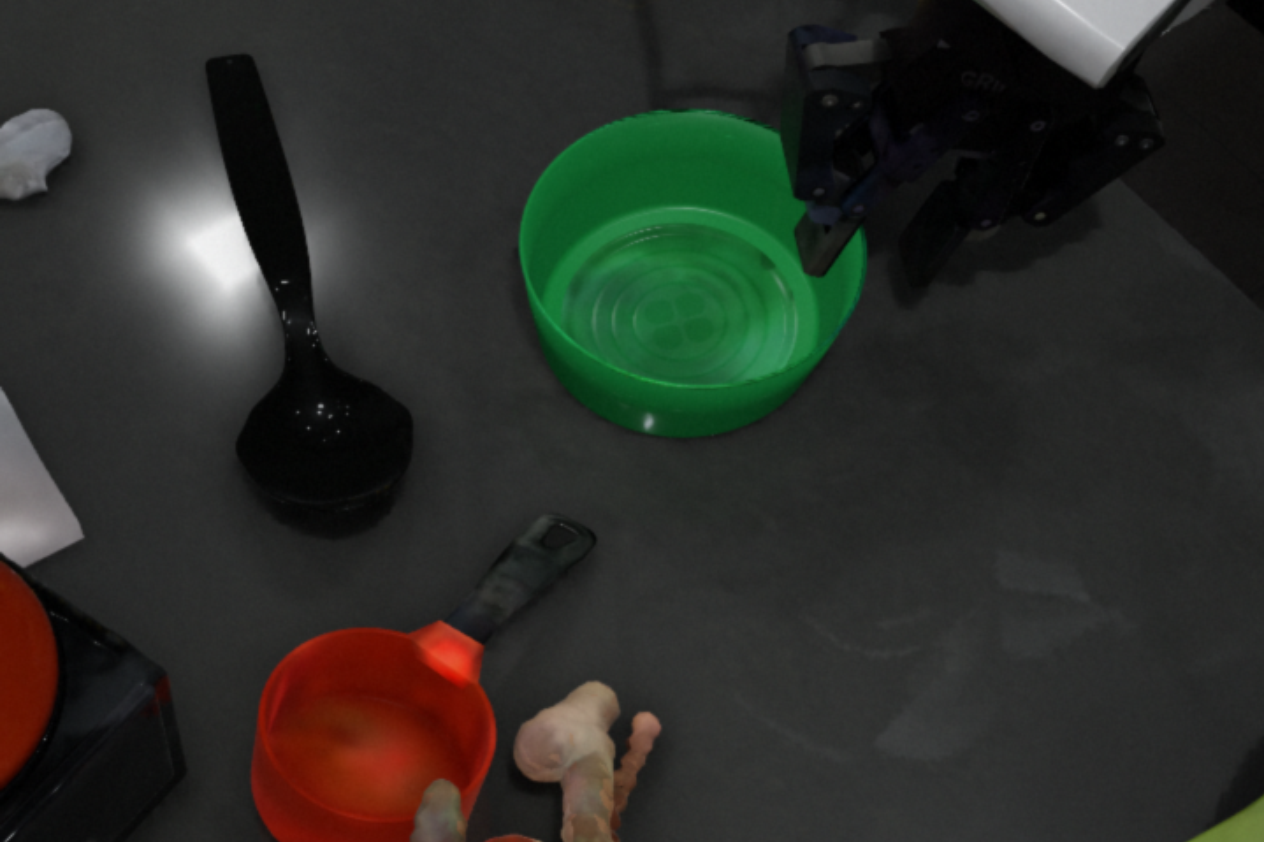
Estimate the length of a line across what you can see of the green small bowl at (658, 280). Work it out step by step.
Actual size ~ 11.9 cm
Edges: (571, 145), (792, 394)
Size in pixels = sqrt((792 - 571)**2 + (394 - 145)**2) = 333 px
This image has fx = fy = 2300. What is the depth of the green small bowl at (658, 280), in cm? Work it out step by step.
Depth = focal length * actual size / size in pixels = 2300 * 11.9 / 333 = 82.2 cm
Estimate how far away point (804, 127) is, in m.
0.721
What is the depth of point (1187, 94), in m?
2.171
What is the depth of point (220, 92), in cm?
84.5
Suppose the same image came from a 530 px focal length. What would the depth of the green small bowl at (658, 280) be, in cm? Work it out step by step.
Depth = focal length * actual size / size in pixels = 530 * 11.9 / 333 = 18.9 cm
